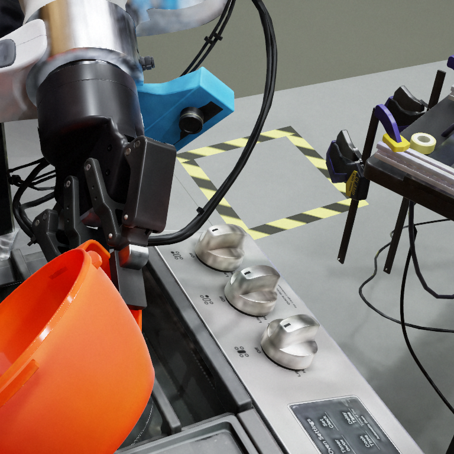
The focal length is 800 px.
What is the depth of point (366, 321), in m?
2.078
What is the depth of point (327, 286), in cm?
217.5
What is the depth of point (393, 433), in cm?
68.5
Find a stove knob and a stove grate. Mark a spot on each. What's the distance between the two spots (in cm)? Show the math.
Stove knob: pixel (297, 338), depth ≈ 70.9 cm
Stove grate: pixel (20, 270), depth ≈ 73.6 cm
Gap in the image plane ≈ 25.9 cm
Depth gap = 73.6 − 70.9 = 2.7 cm
Straight-line distance = √(gap in the image plane² + depth gap²) = √(25.9² + 2.7²) = 26.0 cm
